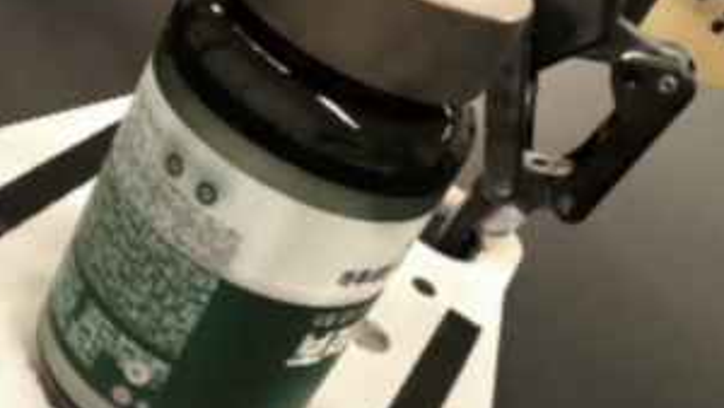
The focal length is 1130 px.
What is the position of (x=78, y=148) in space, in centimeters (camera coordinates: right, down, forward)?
(-7.9, -1.5, 31.2)

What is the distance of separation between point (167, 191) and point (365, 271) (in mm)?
40

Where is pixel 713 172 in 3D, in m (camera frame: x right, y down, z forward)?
(0.186, -0.017, 0.613)

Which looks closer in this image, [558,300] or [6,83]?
[6,83]

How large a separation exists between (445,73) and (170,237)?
0.058 meters

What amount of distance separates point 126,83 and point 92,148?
0.083m

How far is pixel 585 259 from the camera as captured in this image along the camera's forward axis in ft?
1.500

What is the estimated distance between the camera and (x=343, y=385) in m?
0.287

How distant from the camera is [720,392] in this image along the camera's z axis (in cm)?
42.3

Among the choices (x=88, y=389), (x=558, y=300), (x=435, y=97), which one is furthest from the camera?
(x=558, y=300)

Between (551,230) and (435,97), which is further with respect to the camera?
(551,230)

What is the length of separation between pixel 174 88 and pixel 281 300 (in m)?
0.044

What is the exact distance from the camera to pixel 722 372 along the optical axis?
0.436 metres

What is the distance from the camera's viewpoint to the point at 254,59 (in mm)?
192

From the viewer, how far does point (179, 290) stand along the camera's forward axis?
20.9 cm

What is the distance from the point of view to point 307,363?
0.739ft

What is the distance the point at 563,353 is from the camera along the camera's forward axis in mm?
392
